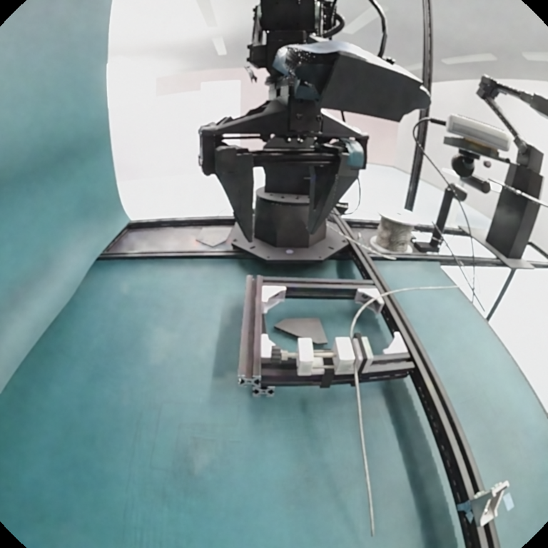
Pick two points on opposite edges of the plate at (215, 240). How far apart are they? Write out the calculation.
Actual span ≈ 6.9 cm
Edges: (196, 237), (228, 237)
Apparent span = 228 - 196 = 32 px
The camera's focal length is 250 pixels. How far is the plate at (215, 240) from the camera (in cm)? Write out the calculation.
Depth = focal length × actual span / apparent span = 250 × 6.9 / 32 = 53.9 cm
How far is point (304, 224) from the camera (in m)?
0.385
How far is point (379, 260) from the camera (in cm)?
44.9
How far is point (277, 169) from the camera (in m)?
0.382
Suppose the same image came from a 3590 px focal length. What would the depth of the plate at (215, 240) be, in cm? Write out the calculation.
Depth = focal length × actual span / apparent span = 3590 × 6.9 / 32 = 774.1 cm
